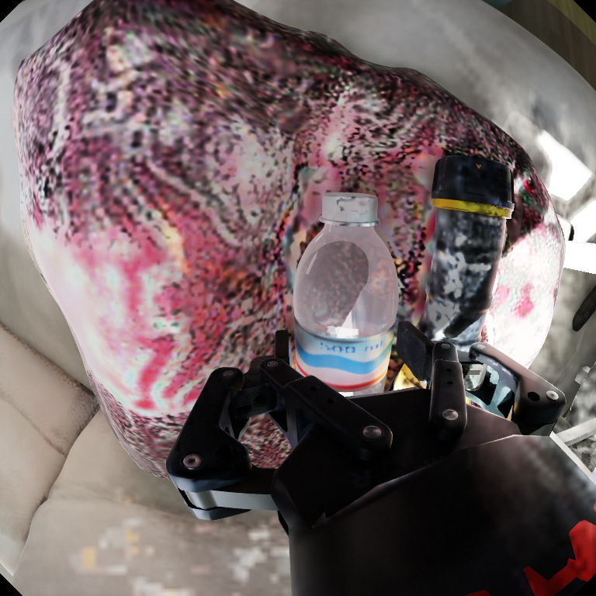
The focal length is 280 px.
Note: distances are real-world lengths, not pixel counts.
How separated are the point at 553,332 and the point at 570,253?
0.524ft

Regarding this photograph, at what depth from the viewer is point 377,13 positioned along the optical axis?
0.467 ft

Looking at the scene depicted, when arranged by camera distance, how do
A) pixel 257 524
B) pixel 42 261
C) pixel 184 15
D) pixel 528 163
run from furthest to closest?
pixel 257 524 > pixel 528 163 > pixel 42 261 > pixel 184 15

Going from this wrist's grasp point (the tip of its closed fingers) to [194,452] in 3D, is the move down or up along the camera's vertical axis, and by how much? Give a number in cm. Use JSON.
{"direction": "down", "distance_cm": 2.0}

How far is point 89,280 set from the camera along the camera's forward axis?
0.09 m

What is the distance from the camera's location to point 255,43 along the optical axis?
83 millimetres

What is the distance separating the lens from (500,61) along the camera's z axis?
14.7 centimetres

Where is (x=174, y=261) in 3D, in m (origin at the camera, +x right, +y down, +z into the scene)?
(-0.051, -0.015, 0.108)

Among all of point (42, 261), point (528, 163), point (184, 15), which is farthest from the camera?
point (528, 163)

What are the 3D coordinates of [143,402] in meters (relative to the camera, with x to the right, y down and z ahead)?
(-0.086, 0.058, 0.133)

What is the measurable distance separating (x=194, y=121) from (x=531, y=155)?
313 millimetres

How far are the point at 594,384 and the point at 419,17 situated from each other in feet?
1.96

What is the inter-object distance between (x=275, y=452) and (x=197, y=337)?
14.7cm

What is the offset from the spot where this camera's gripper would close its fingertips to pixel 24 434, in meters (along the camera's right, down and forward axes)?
(-0.421, 0.173, 0.057)

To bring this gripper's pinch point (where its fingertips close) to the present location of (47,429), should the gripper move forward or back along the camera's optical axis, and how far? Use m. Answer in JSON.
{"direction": "forward", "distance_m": 0.090}

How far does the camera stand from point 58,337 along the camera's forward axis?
0.28 metres

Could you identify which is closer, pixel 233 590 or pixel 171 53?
pixel 171 53

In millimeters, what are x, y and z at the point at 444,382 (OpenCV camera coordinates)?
(51, 30, 86)

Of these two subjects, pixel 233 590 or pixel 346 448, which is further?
pixel 233 590

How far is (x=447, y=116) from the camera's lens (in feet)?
0.43

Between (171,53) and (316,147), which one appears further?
(316,147)

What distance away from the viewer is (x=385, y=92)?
0.13m

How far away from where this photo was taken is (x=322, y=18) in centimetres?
15.0

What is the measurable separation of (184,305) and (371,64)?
0.17 m

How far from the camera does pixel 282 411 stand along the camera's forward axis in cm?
11.7

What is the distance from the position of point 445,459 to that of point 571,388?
0.65 m

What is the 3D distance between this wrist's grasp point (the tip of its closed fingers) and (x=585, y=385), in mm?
532
